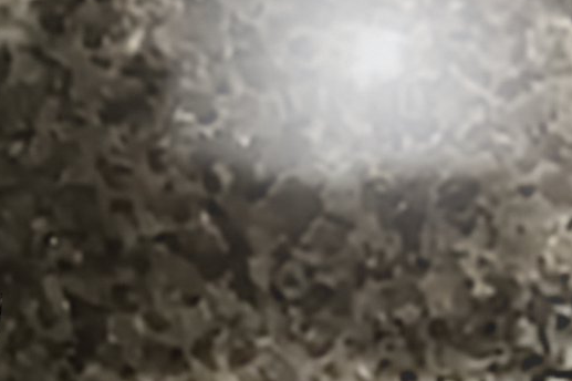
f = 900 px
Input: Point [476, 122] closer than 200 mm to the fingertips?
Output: yes
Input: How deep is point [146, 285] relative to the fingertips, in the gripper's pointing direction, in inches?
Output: 3.0 in
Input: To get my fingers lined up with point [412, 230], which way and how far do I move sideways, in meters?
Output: right 0.083 m
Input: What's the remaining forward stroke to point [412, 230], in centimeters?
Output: 8.3 cm
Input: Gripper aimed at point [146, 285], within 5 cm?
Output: no
